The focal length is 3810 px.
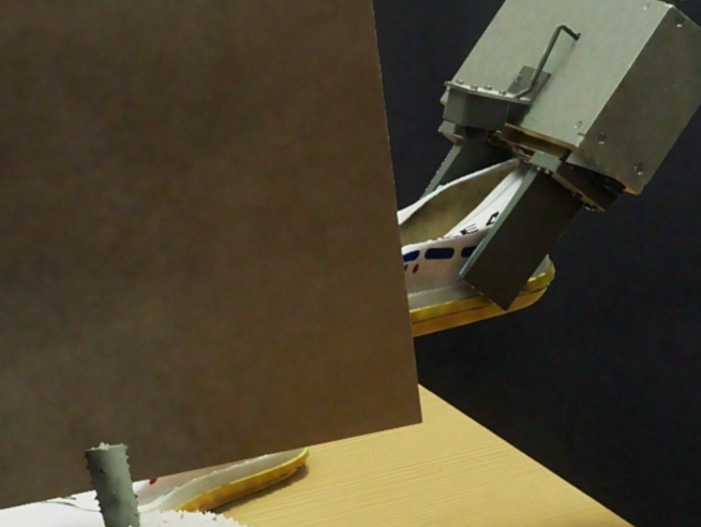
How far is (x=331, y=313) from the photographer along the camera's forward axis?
1.742 metres

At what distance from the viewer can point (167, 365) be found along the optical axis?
1.724m

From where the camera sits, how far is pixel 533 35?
190.6cm

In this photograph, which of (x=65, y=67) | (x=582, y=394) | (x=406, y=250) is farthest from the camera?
(x=582, y=394)

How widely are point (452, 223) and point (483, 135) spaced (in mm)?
63

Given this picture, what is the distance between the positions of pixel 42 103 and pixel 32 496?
0.587 feet

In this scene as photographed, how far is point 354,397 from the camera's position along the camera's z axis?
5.752ft

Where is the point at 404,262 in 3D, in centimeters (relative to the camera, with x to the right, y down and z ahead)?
(2.6, -0.1, 183.1)

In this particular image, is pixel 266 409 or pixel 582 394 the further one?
pixel 582 394

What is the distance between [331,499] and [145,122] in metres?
0.454

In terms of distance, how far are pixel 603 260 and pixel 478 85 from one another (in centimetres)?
111.7

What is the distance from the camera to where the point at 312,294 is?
1.737 m

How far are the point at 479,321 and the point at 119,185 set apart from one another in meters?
1.317

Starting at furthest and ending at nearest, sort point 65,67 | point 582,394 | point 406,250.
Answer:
point 582,394
point 406,250
point 65,67

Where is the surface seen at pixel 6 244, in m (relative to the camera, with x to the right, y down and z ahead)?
(-0.152, -0.009, 1.690)

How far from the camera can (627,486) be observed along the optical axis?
10.121ft

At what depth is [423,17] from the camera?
293.6cm

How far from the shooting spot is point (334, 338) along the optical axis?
5.724ft

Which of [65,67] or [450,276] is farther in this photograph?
[450,276]

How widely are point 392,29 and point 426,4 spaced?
3.2 centimetres

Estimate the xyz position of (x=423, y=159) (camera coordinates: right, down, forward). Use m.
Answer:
(0.057, -0.081, 2.966)

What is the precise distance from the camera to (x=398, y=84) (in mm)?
2951
